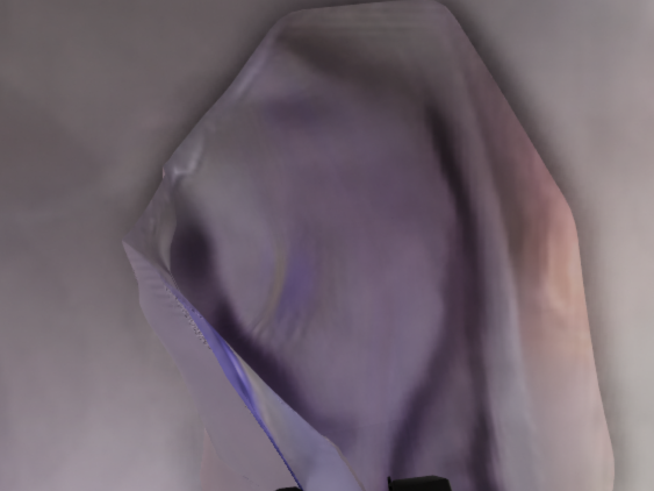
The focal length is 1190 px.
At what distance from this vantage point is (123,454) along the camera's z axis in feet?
0.928

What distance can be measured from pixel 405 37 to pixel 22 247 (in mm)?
101

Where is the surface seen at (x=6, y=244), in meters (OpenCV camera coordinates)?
(-0.075, 0.000, 0.276)

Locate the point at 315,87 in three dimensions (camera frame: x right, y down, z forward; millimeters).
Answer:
(-2, -34, 253)

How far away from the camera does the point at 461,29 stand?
0.249 metres

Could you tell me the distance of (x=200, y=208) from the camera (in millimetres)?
260

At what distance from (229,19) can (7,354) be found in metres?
0.095

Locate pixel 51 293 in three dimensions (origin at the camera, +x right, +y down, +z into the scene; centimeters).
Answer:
(-6.4, 1.1, 27.7)

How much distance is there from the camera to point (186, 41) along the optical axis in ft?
0.857

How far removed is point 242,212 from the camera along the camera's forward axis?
0.259 meters

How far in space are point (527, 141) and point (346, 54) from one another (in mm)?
43

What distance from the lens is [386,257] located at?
256 mm

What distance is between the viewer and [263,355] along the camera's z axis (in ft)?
0.858

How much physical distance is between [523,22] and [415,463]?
0.100 meters

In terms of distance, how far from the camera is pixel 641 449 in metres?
0.267

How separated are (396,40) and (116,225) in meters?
0.077

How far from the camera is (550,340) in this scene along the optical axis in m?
0.258

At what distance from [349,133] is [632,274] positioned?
0.227 ft
